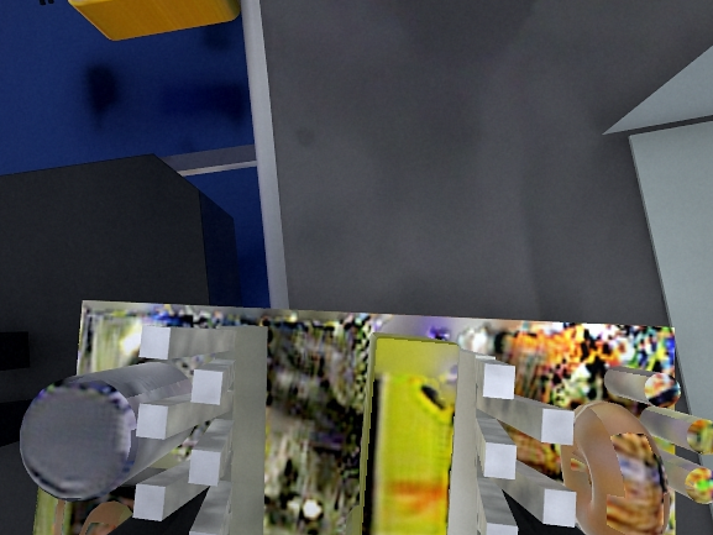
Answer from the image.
**Question:** For this image, is point (289, 328) less than 26 centimetres away from the camera? Write 1 for yes and 0 for no.
**Answer:** 1

**Question:** Estimate depth: point (177, 346).
**Answer:** 7 centimetres

**Question:** Am I right that point (299, 349) is closer to the camera than point (88, 523), or not? Write 1 for yes and 0 for no.
**Answer:** 0

**Question:** What's the z-distance of point (693, 268) from the camera?
**Answer:** 16 centimetres

**Question:** depth of point (262, 526)
**Answer:** 13 centimetres

**Question:** How far off is point (394, 447) from whoever took this picture?
**Answer:** 9 centimetres

